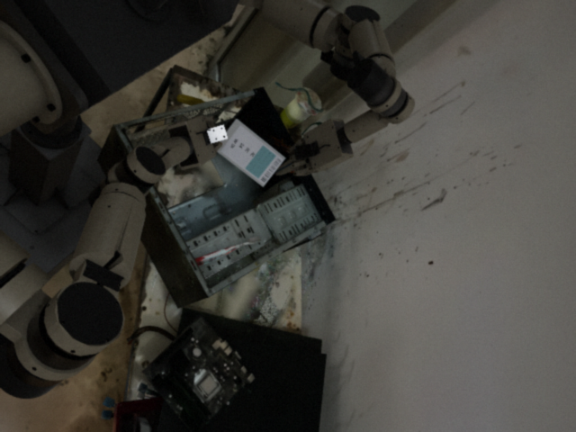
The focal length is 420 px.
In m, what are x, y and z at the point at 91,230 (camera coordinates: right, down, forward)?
(-0.237, 0.018, 0.503)

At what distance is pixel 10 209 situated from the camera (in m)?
1.290

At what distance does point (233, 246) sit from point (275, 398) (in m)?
0.352

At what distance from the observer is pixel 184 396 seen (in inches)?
31.40

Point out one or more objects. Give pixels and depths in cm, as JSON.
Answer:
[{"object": "motherboard", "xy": [185, 370], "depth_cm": 82.0}, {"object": "yellow green drink cup", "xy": [293, 110], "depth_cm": 124.9}]

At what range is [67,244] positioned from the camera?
1358mm

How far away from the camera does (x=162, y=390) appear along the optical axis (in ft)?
2.577

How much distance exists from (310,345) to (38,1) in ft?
3.003

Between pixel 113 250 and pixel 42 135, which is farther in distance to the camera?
pixel 42 135

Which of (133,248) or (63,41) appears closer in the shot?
(133,248)

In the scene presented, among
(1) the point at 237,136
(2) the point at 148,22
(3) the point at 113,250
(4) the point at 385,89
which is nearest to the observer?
(3) the point at 113,250

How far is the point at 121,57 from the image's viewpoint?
0.589 metres

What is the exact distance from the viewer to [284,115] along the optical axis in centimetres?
128.8

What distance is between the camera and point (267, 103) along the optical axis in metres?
1.071

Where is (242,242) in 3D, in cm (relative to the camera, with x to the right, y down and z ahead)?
(-10.3, 6.0, 94.8)

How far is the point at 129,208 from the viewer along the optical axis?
1.797 ft

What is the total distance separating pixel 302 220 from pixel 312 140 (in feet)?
0.794

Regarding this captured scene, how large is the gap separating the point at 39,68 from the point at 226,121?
2.210 ft
